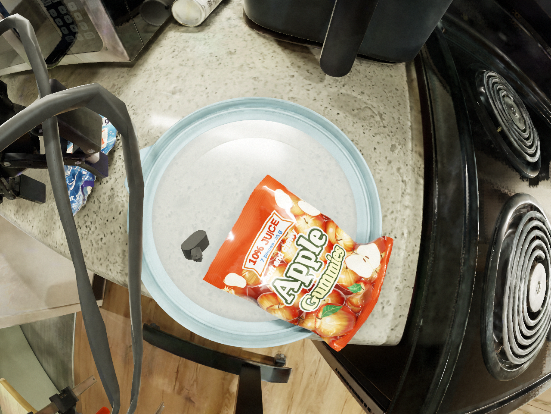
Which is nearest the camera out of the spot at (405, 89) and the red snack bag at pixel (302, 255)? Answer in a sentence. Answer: The red snack bag at pixel (302, 255) is the nearer one.
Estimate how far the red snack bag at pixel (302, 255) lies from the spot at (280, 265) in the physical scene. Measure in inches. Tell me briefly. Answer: About 0.7 inches.
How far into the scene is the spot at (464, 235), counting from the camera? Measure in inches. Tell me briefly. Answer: Depth: 6.2 inches.
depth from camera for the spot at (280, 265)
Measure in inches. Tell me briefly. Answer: 6.9 inches.
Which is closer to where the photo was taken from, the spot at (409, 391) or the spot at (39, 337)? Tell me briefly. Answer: Closer: the spot at (409, 391)
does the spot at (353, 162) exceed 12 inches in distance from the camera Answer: No
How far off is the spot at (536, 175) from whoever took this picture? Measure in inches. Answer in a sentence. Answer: The camera is 7.6 inches from the spot at (536, 175).
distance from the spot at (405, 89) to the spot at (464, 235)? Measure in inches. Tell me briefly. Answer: Close to 7.9 inches.
